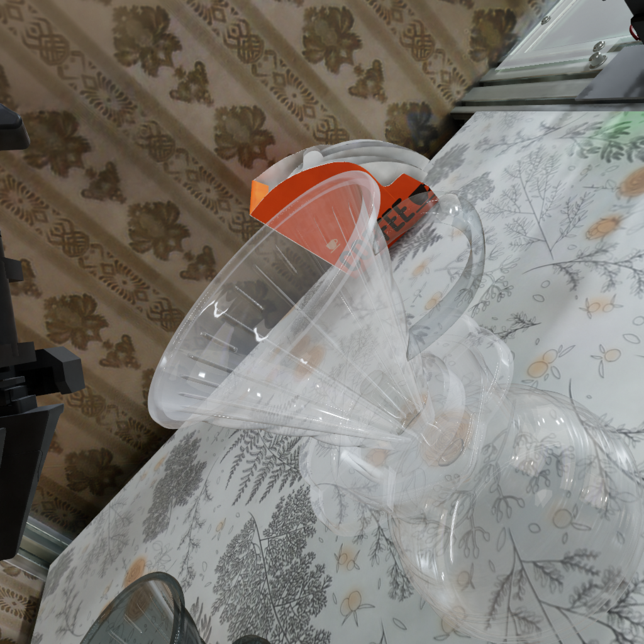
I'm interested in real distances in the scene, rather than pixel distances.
Prompt: What's the straight distance from the spot at (x=344, y=18) over to the spot at (x=82, y=177)? Round it. Write numbers in words.
Response: Thirty-three centimetres

Prompt: Looking at this photo, what's the depth of the spot at (x=337, y=122)? Round it. Write numbers in words.
Response: Sixty-nine centimetres

Prompt: Can you tell how far the spot at (x=412, y=172) is from the camera? Round it. Write numbers in words.
Response: Fifty-seven centimetres

